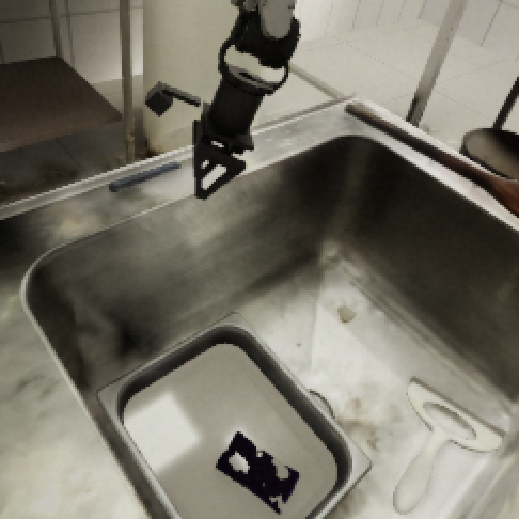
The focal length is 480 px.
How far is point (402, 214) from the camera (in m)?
0.897
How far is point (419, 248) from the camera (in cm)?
89.3
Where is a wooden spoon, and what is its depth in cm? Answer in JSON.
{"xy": [515, 193], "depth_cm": 78.2}
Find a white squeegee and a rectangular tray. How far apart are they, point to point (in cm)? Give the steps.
White squeegee: pixel (409, 483), depth ≈ 71.5 cm
Rectangular tray: pixel (182, 426), depth ≈ 71.4 cm
Offset across the image ≈ 34.8 cm
Depth offset = 71.5 - 71.4 = 0.1 cm
Distance = √(offset across the image² + depth offset²) = √(34.8² + 0.1²) = 34.8 cm
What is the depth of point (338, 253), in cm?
105.8
